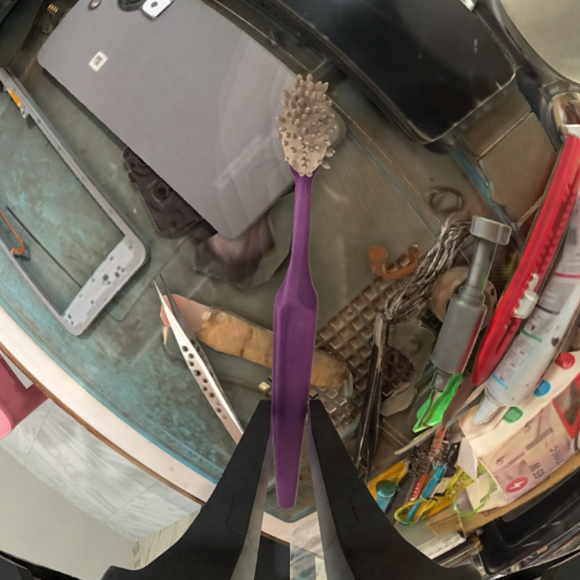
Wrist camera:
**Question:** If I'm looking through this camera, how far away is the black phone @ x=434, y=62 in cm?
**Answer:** about 10.5cm

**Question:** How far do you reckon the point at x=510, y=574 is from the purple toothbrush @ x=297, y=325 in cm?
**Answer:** about 13.0cm

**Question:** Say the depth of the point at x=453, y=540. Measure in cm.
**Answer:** about 16.2cm

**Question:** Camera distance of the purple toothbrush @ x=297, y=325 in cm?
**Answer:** about 10.4cm

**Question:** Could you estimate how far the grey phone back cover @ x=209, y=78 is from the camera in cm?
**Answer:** about 11.9cm

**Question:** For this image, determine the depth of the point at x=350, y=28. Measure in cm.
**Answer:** about 10.2cm

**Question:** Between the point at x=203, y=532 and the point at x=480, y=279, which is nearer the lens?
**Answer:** the point at x=203, y=532

